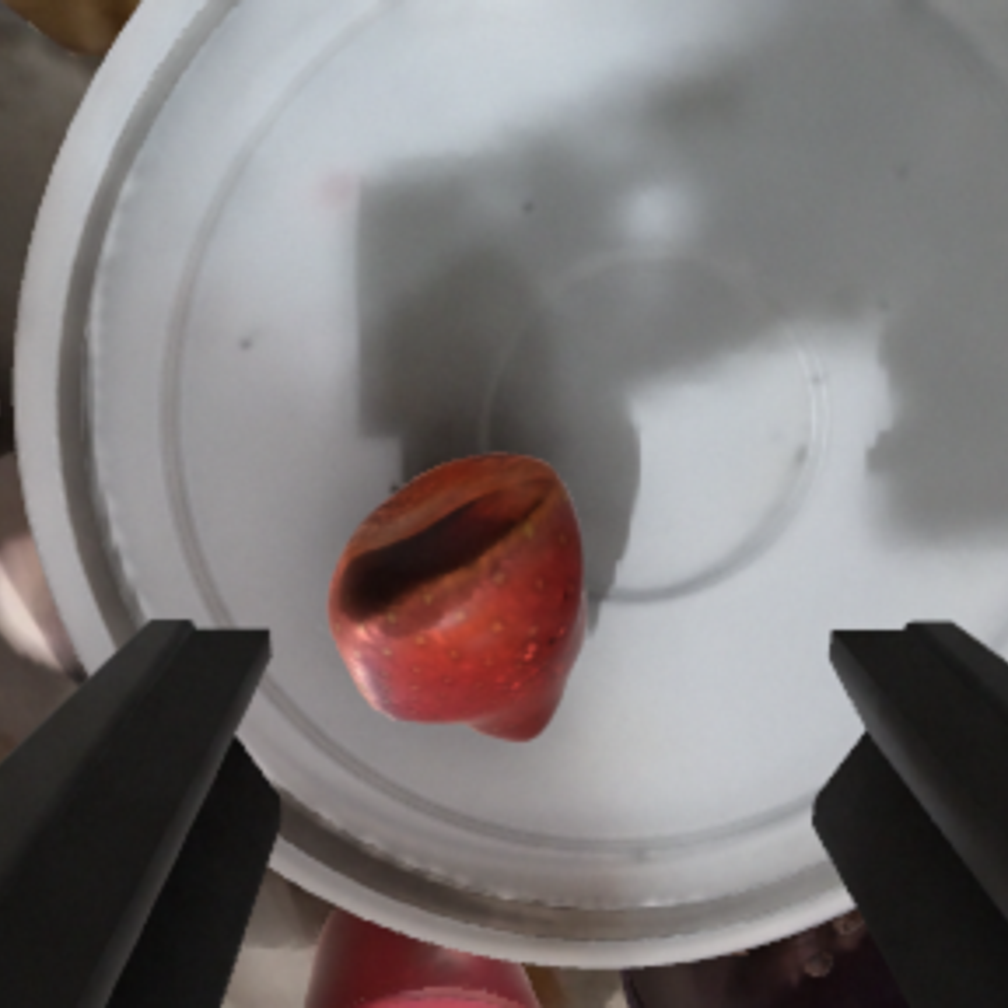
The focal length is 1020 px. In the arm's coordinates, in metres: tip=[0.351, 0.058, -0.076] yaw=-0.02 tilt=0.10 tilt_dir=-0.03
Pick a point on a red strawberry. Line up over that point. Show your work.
Red strawberry: pixel (477, 610)
Spot straight below the gripper: (517, 623)
Gap right in the picture ≈ -0.005 m
Gap up in the picture ≈ 0.002 m
Picture right, in the arm's axes = (cos(yaw), sin(yaw)) = (cos(-0.02), sin(-0.02)) = (1.000, -0.020)
Picture up, in the arm's axes = (-sin(yaw), cos(yaw)) = (0.020, 1.000)
Move = gap right * picture right + gap up * picture up = -0.005 * (1.000, -0.020) + 0.002 * (0.020, 1.000) = (-0.005, 0.002) m
Goal = tip + move = (0.351, 0.058) + (-0.005, 0.002) = (0.346, 0.060) m
Distance to move = sqrt((-0.005)^2 + 0.002^2) = 0.005 m
Lined up already (within 0.02 m)? 0.005 < 0.02, so yes
